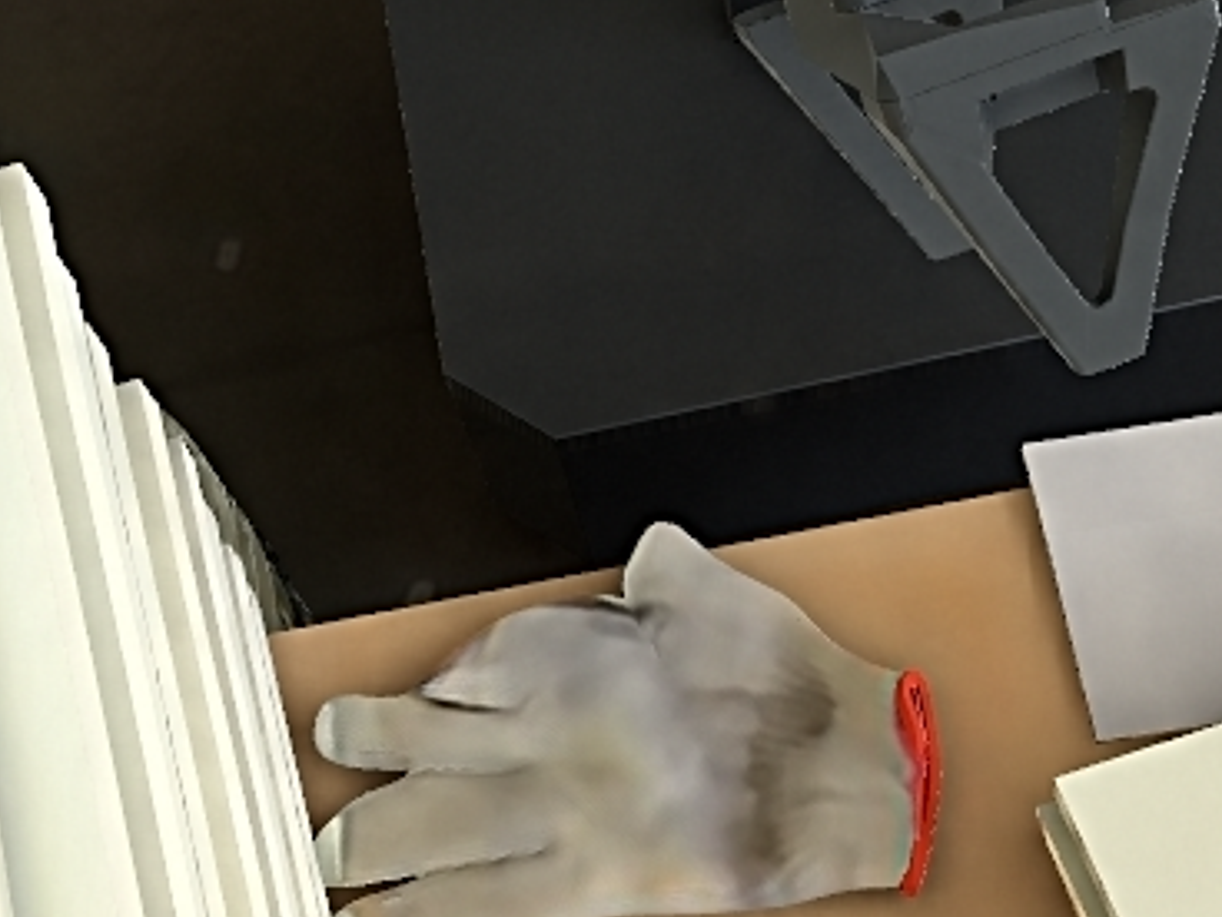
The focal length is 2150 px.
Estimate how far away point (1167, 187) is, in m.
0.428
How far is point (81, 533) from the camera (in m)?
0.426
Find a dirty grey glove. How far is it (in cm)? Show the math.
Pixel: (695, 809)
Edges: (382, 769), (925, 688)
Size in pixels = √((925 - 382)² + (769 - 688)²) = 549 px
True size ≈ 16.2 cm
Depth = focal length × true size / size in pixels = 2150 × 16.2 / 549 = 63.4 cm
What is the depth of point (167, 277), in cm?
171.1
